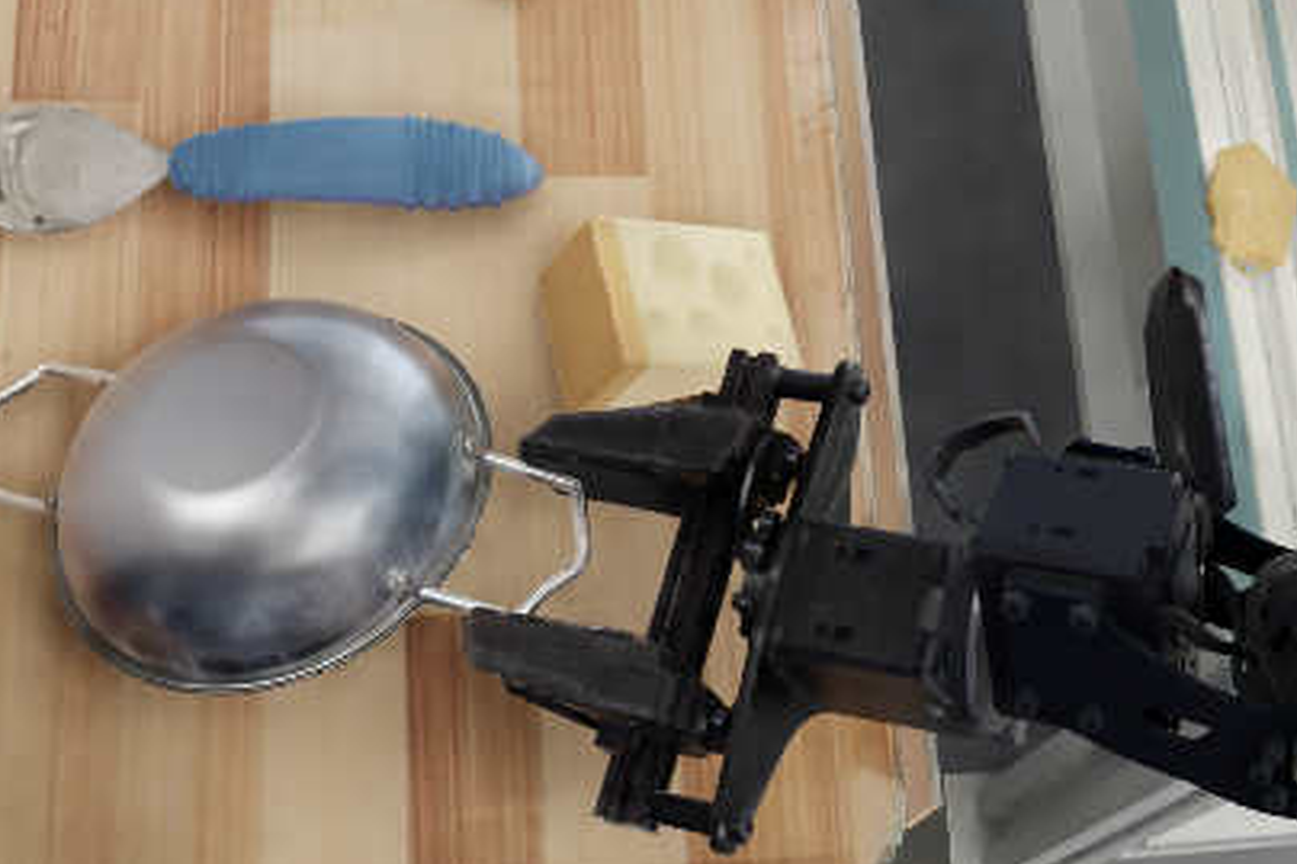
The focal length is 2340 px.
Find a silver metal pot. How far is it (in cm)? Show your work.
Position in the image: (194, 499)
Endpoints: (223, 308), (326, 670)
Apparent size = sqrt((326 - 223)**2 + (670 - 308)**2) = 376 px
Physical size ~ 8.0 cm
Distance = focal length * physical size / apparent size = 2340 * 8.0 / 376 = 49.8 cm
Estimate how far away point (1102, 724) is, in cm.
41.5
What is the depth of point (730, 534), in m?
0.47
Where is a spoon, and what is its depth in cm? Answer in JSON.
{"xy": [390, 155], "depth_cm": 54.0}
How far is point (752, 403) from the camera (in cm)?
47.9
